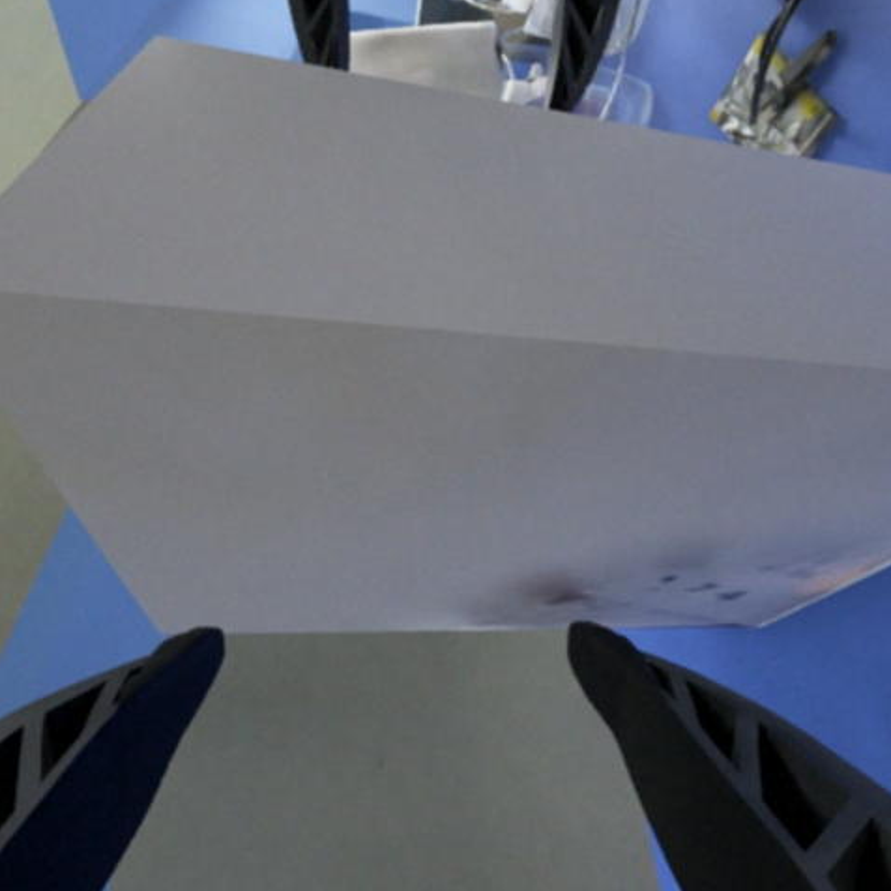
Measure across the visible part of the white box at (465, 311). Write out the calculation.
Real span ≈ 20.1 cm
Opposite edges: (465, 94), (465, 630)
Apparent span = 630 - 94 = 536 px
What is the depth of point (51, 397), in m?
0.106
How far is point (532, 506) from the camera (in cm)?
15.4
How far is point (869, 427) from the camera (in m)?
0.133
